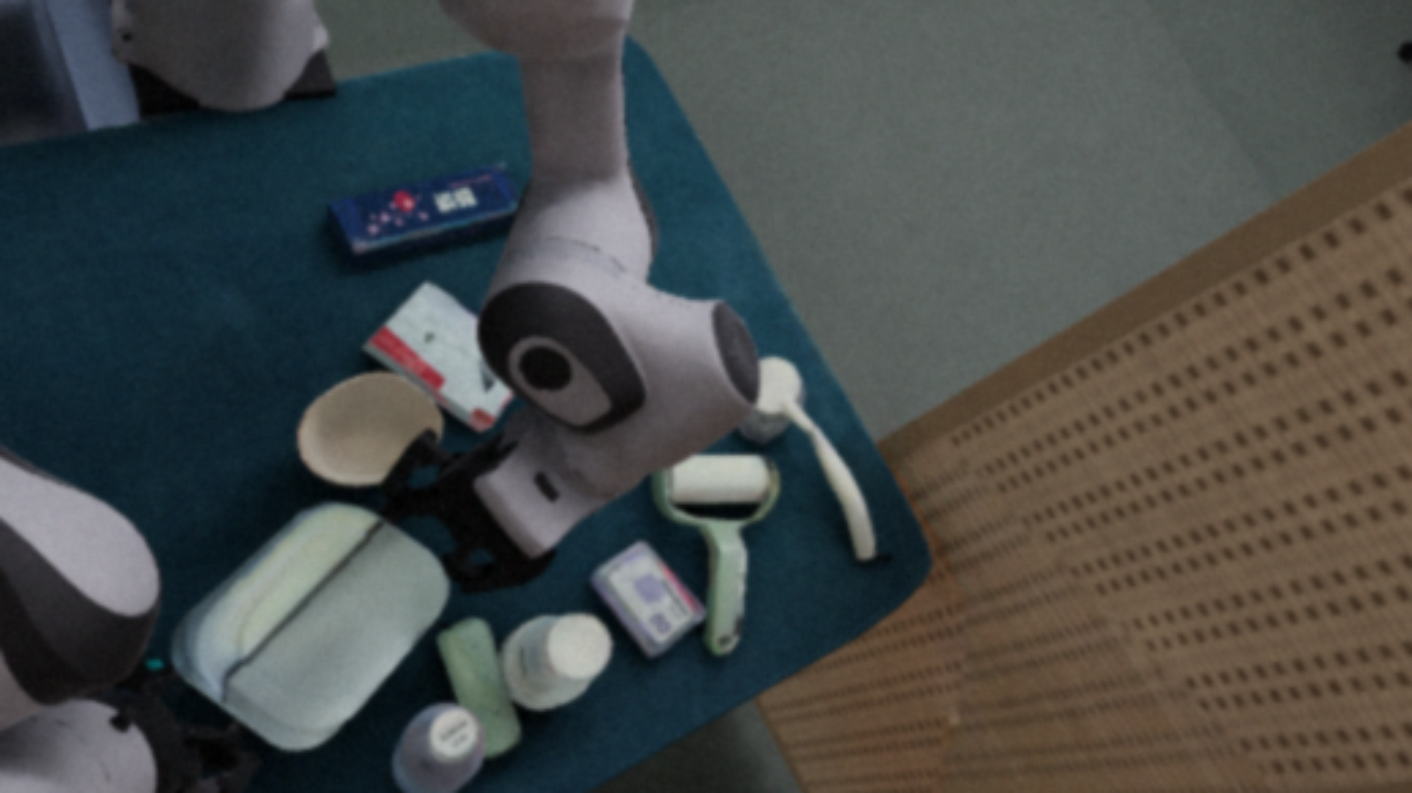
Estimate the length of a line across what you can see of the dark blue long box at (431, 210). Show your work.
Actual span ≈ 17.6 cm
Edge pixels: (335, 235), (517, 189)
Apparent span = √((517 - 335)² + (235 - 189)²) = 188 px
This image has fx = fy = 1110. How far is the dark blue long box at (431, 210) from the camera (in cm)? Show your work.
Distance = focal length × actual span / apparent span = 1110 × 17.6 / 188 = 103.9 cm
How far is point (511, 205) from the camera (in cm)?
105.9
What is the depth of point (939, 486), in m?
1.168
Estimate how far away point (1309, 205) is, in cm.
73.0
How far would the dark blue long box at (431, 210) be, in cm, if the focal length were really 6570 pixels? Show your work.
Distance = focal length × actual span / apparent span = 6570 × 17.6 / 188 = 615.1 cm
